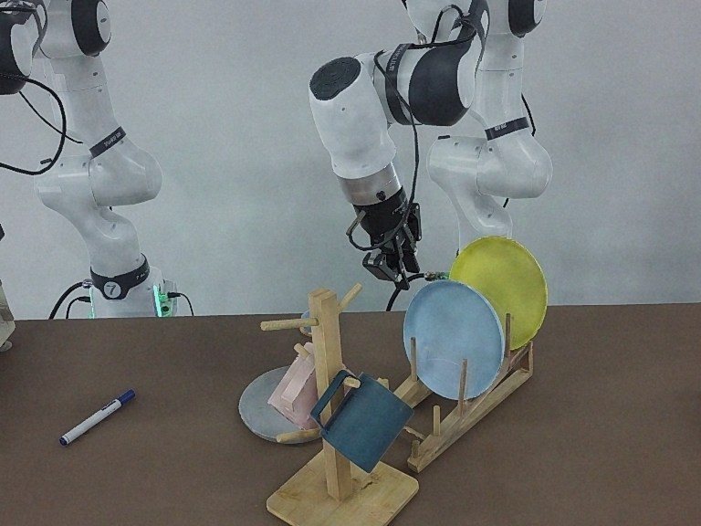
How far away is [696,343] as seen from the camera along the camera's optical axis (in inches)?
52.51

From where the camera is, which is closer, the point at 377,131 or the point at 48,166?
the point at 377,131

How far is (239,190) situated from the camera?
196.1 centimetres

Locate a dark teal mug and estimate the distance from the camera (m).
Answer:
(376, 428), 0.918 m

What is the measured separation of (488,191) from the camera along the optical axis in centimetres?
147.4

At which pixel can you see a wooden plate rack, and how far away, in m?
(443,438), 1.115 m

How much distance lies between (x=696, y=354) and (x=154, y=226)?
4.429 feet

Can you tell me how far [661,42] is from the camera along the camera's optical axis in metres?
1.735

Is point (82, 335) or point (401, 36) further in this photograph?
point (401, 36)

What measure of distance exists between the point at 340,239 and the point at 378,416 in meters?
1.128

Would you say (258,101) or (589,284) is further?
(589,284)

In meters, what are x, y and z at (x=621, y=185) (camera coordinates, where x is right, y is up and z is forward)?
(0.679, 0.194, 1.909)

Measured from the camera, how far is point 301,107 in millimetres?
1847

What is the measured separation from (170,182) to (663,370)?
1262 mm

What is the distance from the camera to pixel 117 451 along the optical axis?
117.6 centimetres

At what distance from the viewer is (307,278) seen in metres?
2.080

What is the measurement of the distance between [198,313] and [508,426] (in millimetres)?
1191

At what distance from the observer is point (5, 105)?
6.159 ft

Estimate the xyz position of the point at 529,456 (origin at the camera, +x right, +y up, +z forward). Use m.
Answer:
(0.263, -0.283, 1.117)
